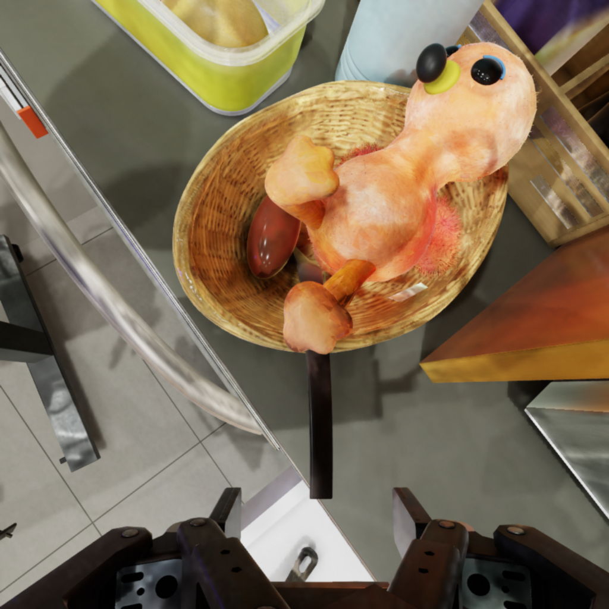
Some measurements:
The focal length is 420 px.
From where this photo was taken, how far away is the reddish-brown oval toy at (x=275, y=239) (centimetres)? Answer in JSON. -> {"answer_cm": 28.2}
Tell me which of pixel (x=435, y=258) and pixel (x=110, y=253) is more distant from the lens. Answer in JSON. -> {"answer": "pixel (x=110, y=253)"}
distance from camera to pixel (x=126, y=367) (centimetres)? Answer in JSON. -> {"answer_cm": 108.5}
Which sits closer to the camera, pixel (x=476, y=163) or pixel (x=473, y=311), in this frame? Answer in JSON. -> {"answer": "pixel (x=476, y=163)"}
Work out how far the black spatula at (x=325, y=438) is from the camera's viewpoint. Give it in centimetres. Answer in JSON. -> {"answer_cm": 22.6}
